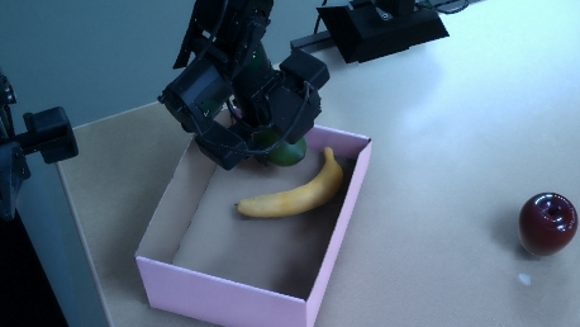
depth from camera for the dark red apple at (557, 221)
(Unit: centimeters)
Around 112 centimetres.
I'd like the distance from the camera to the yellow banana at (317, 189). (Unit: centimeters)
Around 122 centimetres.
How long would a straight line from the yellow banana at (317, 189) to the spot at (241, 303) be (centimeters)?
Around 22 centimetres.
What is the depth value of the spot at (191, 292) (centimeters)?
Around 109 centimetres.
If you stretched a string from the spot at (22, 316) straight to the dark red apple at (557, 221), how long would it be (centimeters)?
Around 98 centimetres.
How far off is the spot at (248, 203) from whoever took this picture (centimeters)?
Around 121 centimetres.
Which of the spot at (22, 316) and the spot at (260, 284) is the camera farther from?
The spot at (22, 316).
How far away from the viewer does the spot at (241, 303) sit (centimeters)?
Around 107 centimetres.
